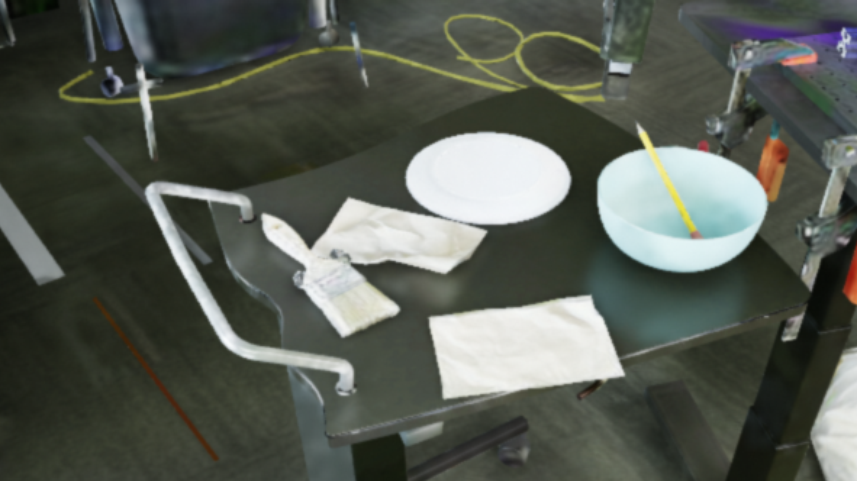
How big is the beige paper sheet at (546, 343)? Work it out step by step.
Actual span ≈ 16.4 cm
Opposite edges: (436, 358), (608, 335)
Span in pixels = √((608 - 436)² + (358 - 335)²) = 174 px
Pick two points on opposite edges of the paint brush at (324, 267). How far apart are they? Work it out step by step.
Actual span ≈ 5.9 cm
Opposite edges: (303, 289), (343, 250)
Span in pixels = √((343 - 303)² + (289 - 250)²) = 56 px
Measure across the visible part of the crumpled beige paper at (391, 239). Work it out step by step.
Actual span ≈ 15.8 cm
Opposite edges: (329, 226), (469, 257)
Span in pixels = √((469 - 329)² + (257 - 226)²) = 143 px
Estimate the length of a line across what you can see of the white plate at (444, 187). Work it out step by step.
Actual span ≈ 18.9 cm
Opposite edges: (406, 178), (569, 178)
Span in pixels = 569 - 406 = 163 px
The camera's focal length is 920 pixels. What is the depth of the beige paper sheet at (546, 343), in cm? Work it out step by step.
Depth = focal length · actual span / span in pixels = 920 · 16.4 / 174 = 86.7 cm
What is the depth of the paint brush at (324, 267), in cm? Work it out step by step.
Depth = focal length · actual span / span in pixels = 920 · 5.9 / 56 = 96.9 cm
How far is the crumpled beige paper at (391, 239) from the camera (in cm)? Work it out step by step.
Depth = focal length · actual span / span in pixels = 920 · 15.8 / 143 = 101.7 cm
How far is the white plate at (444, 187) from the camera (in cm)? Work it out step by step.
Depth = focal length · actual span / span in pixels = 920 · 18.9 / 163 = 106.7 cm
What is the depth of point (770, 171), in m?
1.126
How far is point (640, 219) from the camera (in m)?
0.998
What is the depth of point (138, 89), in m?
2.219
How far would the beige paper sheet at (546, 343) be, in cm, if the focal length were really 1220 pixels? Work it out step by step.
Depth = focal length · actual span / span in pixels = 1220 · 16.4 / 174 = 115.0 cm
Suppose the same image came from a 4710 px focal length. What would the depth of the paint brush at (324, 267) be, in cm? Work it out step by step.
Depth = focal length · actual span / span in pixels = 4710 · 5.9 / 56 = 496.2 cm
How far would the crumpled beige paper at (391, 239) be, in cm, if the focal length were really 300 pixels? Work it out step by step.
Depth = focal length · actual span / span in pixels = 300 · 15.8 / 143 = 33.1 cm
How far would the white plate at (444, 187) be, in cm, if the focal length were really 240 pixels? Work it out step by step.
Depth = focal length · actual span / span in pixels = 240 · 18.9 / 163 = 27.8 cm
